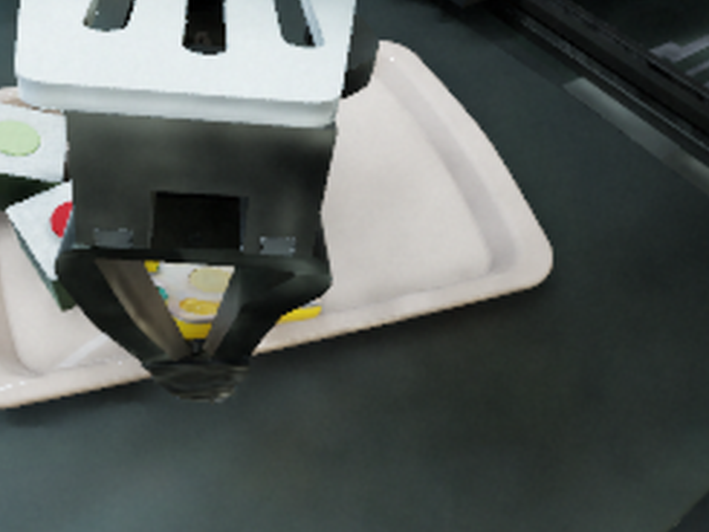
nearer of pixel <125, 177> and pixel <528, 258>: Pixel <125, 177>.
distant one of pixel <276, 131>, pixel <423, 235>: Pixel <423, 235>.
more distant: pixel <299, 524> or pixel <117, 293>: Pixel <299, 524>.
